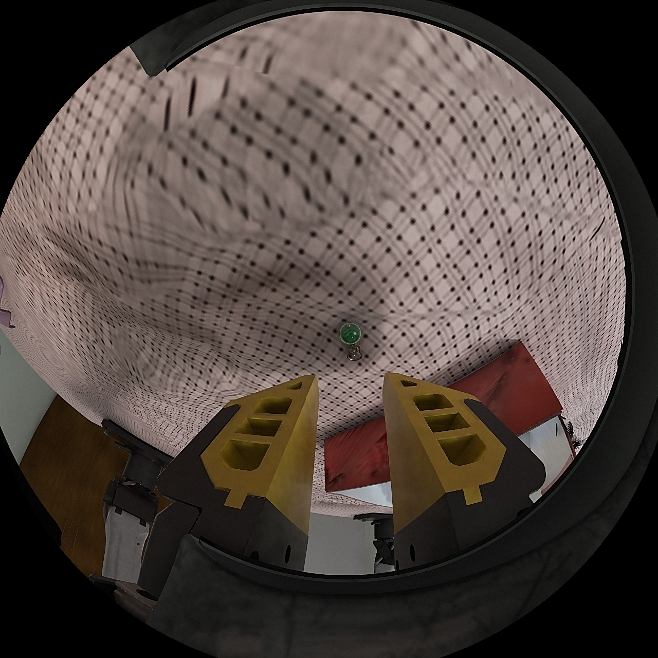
Find the distance between the spot at (x=303, y=401) and the camera. I'd estimate 2.8 inches.
Any idea how far the green bead earring at (x=352, y=331) is from the spot at (x=115, y=489)? About 16.5 inches, straight-line.
How far away from the viewer does the spot at (x=416, y=410) sit? Approximately 2.4 inches.
Camera distance of the green bead earring at (x=352, y=331)? Depth: 4.2 inches.
I need to know: is the spot at (x=115, y=489) nearer the camera than the spot at (x=390, y=465) is? No
The spot at (x=544, y=419) or the spot at (x=326, y=454), which one's closer? The spot at (x=544, y=419) is closer to the camera.
distance camera the spot at (x=252, y=548) Depth: 1.0 inches.
Find the distance between the spot at (x=416, y=410) and the spot at (x=544, y=419). Around 3.4 inches, point to point.
